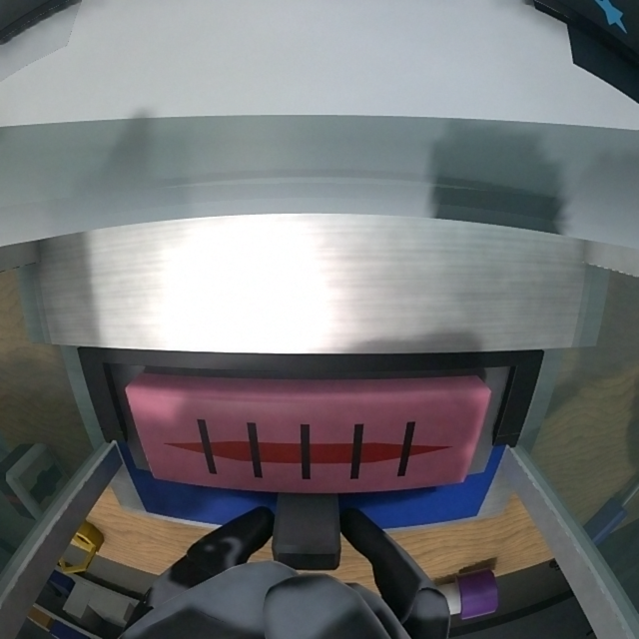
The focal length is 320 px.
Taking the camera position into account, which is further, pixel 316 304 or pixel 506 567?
pixel 506 567

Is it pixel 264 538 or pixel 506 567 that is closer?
pixel 264 538

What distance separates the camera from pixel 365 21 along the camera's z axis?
0.255 ft

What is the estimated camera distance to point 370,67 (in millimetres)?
84

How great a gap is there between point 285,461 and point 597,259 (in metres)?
0.11

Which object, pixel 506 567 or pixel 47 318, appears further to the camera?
pixel 506 567

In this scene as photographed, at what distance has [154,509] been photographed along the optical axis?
125 millimetres

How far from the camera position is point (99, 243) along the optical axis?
0.07 m

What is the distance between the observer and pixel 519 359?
8.7 centimetres

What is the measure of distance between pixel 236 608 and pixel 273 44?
14.1 centimetres

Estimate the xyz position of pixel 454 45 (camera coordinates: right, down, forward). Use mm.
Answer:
(49, -99, 79)

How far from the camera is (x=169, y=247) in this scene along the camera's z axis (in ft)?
0.24

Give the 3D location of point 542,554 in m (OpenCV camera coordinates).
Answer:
(0.183, 0.193, 0.169)

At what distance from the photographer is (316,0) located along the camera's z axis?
0.07 meters

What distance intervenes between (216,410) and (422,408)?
58 mm

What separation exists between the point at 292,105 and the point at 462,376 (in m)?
0.10

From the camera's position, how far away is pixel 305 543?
0.08 meters
